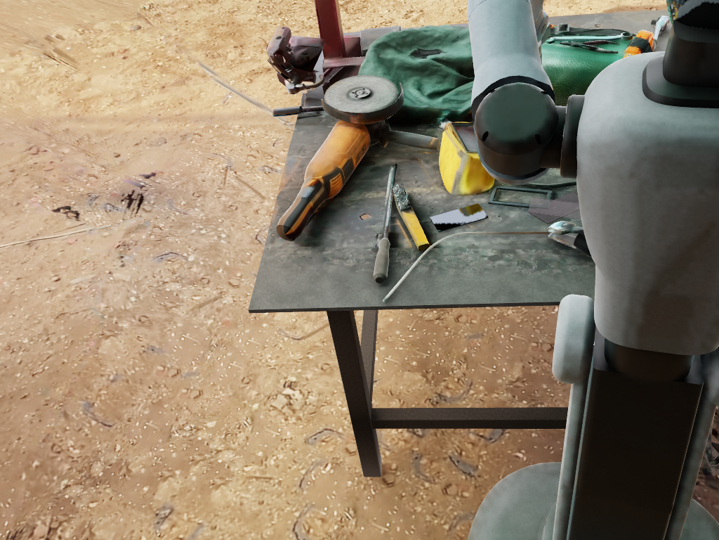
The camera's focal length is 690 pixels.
Operator: Estimate the distance that separates the surface at 716,391 and the yellow wire brush at 413,221. (Unit: m) Answer in a sentence.
Robot: My estimate is 0.64m.
Operator: Check: the orange angle grinder at 380,103 nearer than 0.73m to camera?
Robot: no
Operator: Need the closer of the yellow wire brush at 413,221 and the surface at 637,382 to the camera. Answer in a sentence.
Robot: That would be the surface at 637,382.
Operator: Next: depth of the rectangular glass plate at 455,221 minus depth of the surface at 716,391. (Unit: m) Tell me briefly.
Robot: Around 0.42m deeper.
Operator: Depth reading at the electrode holder at 581,244? (Unit: m) Tell me briefly.
Robot: Around 1.28m.
